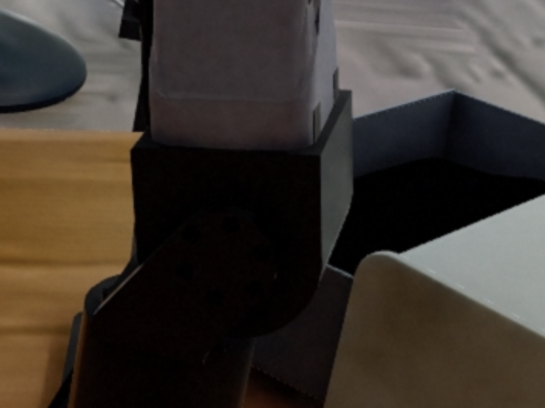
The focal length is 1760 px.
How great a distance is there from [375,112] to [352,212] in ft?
0.347

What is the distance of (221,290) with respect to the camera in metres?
0.573

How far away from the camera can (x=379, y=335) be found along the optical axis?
2.230 ft

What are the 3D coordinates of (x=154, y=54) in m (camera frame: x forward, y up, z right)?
(0.567, 0.048, -0.038)

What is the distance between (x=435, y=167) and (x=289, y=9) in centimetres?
35.2

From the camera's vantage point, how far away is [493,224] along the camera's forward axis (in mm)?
739

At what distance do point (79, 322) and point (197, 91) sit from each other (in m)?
0.195

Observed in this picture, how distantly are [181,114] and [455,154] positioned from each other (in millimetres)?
391

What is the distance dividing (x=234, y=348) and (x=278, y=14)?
0.127 meters

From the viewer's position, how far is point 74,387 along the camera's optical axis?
0.628m

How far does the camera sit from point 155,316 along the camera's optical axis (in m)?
0.581

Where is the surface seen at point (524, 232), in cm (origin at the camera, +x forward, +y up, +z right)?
(73.7, -1.2, 10.6)

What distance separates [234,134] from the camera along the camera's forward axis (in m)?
0.561

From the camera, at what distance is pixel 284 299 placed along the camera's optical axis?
0.577 meters

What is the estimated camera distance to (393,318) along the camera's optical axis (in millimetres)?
673

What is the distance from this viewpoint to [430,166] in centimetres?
89.3

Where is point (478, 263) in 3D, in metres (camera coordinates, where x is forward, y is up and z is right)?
(0.702, -0.024, 0.082)
